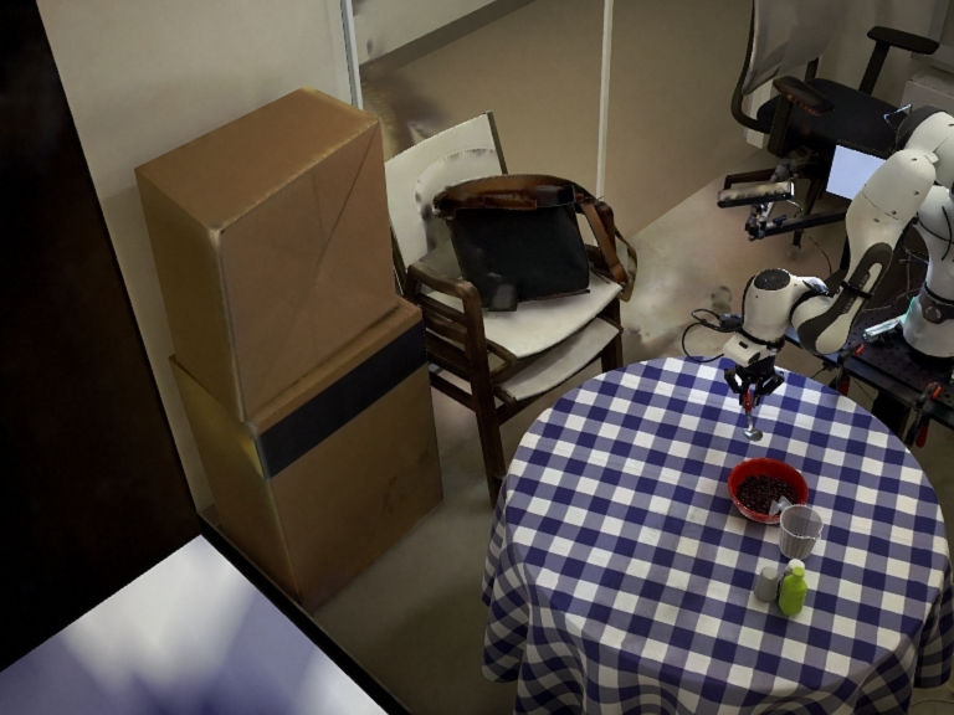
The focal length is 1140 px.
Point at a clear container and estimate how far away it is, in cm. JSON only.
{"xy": [804, 518], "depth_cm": 231.8}
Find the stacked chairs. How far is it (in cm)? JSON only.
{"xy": [553, 370], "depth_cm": 322.5}
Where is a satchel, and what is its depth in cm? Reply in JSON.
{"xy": [499, 220], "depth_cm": 319.8}
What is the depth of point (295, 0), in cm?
268.1
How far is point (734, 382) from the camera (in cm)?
248.0
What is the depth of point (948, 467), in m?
3.451
